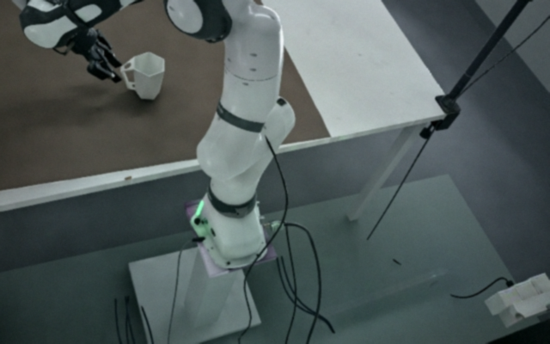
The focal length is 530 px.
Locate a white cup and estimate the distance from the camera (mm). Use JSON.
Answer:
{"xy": [144, 70], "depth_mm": 1421}

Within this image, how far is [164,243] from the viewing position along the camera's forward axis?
6.629 ft

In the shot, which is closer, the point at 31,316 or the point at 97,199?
the point at 31,316

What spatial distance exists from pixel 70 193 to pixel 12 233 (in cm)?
83.7

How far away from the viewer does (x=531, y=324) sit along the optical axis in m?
2.201

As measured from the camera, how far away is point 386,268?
2190 millimetres

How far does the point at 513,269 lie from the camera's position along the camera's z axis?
2343mm

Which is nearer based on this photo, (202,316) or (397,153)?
(202,316)

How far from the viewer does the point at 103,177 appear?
1.266m

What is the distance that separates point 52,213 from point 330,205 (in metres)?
1.122

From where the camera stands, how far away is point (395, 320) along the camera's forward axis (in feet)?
6.779

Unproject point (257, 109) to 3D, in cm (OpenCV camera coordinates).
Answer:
(-3.4, -11.9, 101.3)

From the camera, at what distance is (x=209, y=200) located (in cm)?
130.1

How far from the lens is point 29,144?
126.9 centimetres

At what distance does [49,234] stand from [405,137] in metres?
1.328

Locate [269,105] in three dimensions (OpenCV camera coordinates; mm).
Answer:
(-11, -129, 1022)

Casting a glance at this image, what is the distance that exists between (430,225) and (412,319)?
0.469 m
